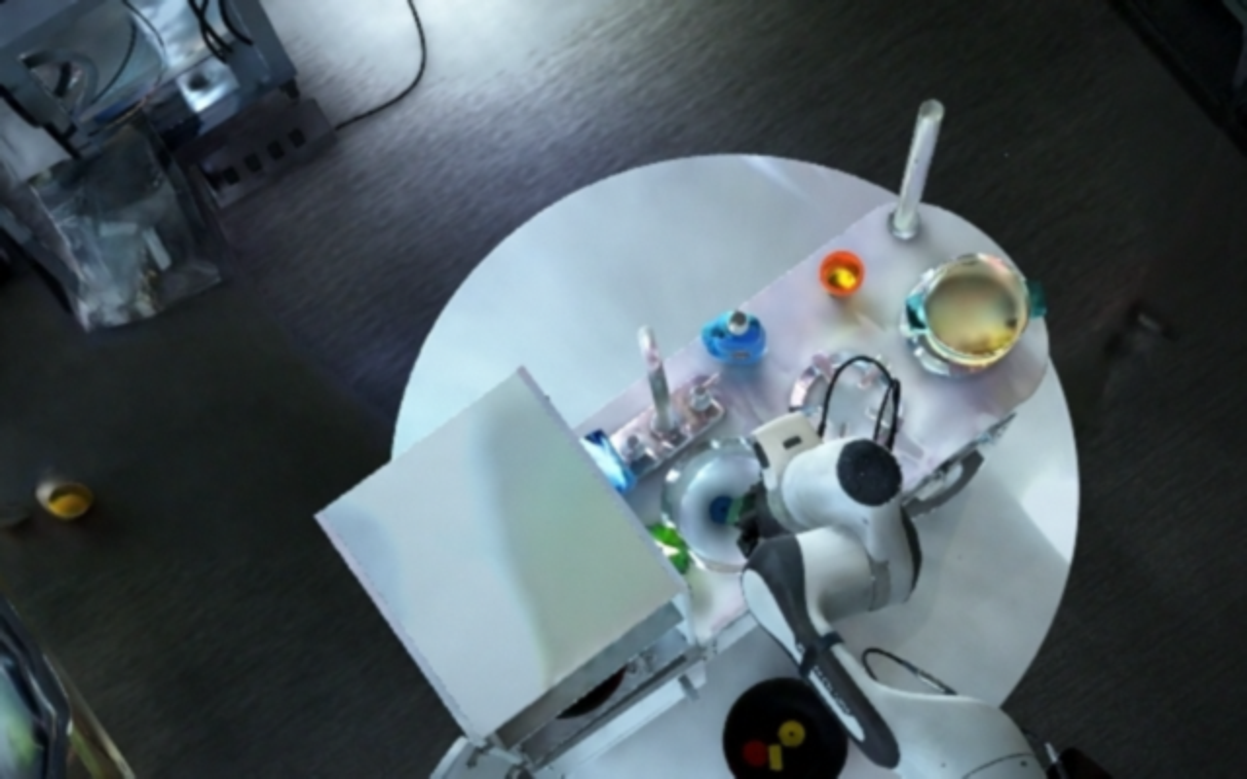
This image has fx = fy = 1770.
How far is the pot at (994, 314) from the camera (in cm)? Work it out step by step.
True span: about 13.2 cm
Edges: (933, 348), (1012, 268)
Span in the image = sqrt((1012 - 933)^2 + (348 - 268)^2) = 112 px
Distance = focal length * true span / span in the image = 1770 * 13.2 / 112 = 208.6 cm
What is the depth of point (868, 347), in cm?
215.6
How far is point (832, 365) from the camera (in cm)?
214.3
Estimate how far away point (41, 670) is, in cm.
236.9
